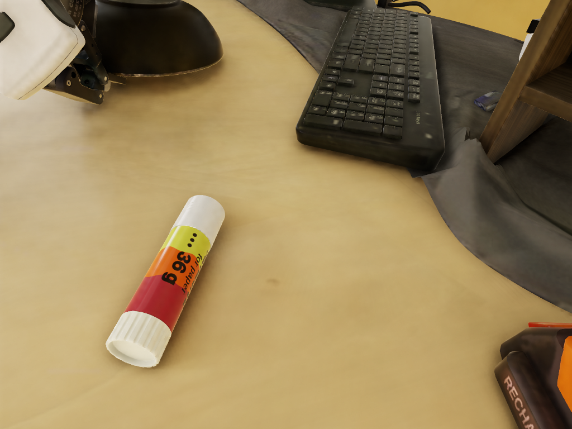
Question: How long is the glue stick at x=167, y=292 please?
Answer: Roughly 85 millimeters.

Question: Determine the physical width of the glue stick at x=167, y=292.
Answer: Roughly 28 millimeters.

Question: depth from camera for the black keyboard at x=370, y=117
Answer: Roughly 381 millimeters.

